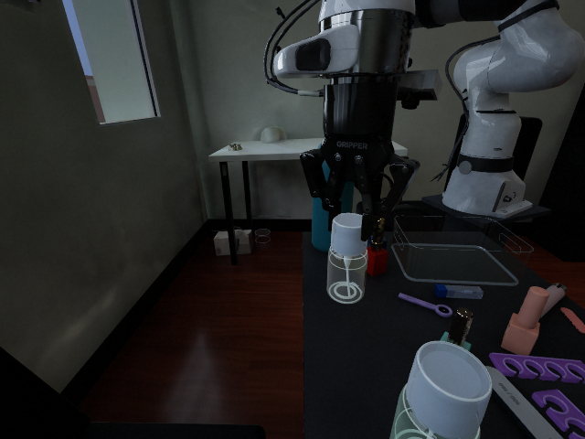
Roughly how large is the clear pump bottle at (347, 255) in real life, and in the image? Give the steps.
Actual size ≈ 12.2 cm
Edge pixels: (344, 303), (351, 213)
Size in the image = √((351 − 344)² + (303 − 213)²) = 90 px
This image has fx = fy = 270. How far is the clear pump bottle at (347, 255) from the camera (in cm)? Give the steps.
Depth = focal length × actual size / size in the image = 270 × 12.2 / 90 = 36.6 cm
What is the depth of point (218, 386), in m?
1.057
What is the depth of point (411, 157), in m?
1.960
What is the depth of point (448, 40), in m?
1.660
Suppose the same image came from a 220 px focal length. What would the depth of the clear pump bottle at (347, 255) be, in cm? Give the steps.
Depth = focal length × actual size / size in the image = 220 × 12.2 / 90 = 29.8 cm
